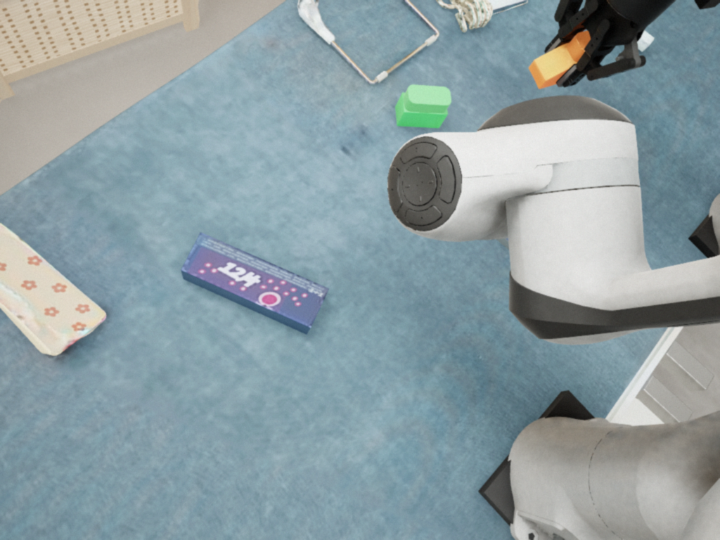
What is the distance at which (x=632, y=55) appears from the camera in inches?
24.06

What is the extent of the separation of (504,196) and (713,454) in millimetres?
273

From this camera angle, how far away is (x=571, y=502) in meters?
0.576

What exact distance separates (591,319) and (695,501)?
20.6 centimetres

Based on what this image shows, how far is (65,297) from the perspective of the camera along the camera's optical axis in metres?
0.611

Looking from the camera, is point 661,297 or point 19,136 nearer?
point 661,297

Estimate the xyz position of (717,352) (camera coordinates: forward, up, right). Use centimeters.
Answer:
(168.5, -24.4, 105.8)

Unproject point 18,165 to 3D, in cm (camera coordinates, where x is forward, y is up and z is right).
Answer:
(140.7, 25.8, -84.3)

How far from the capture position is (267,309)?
65.1 cm

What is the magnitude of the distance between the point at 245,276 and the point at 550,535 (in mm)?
457

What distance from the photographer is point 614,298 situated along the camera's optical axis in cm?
36.3

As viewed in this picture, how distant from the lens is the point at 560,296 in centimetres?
39.6

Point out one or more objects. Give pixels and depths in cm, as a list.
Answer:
- dark blue box (280,295): 65.6 cm
- green block (428,108): 76.3 cm
- cream flower-patterned container (56,326): 60.1 cm

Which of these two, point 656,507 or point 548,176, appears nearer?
point 548,176

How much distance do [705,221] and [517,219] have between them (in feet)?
1.950

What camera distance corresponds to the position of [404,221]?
0.433m

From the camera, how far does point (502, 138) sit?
1.325ft

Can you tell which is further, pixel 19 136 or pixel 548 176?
pixel 19 136
